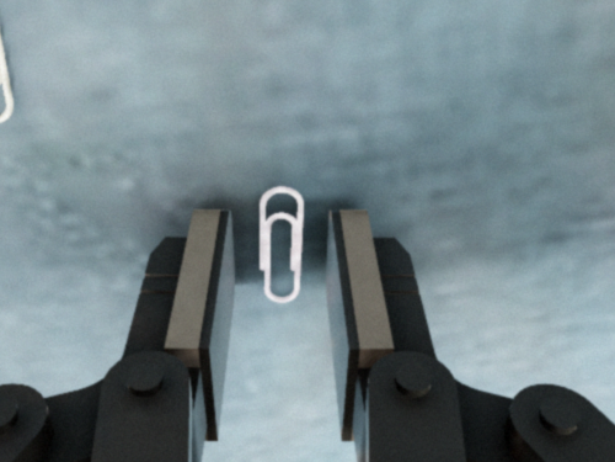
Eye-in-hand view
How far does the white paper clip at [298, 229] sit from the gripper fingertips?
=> 0.009 m.
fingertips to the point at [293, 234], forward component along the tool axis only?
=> 0.007 m.
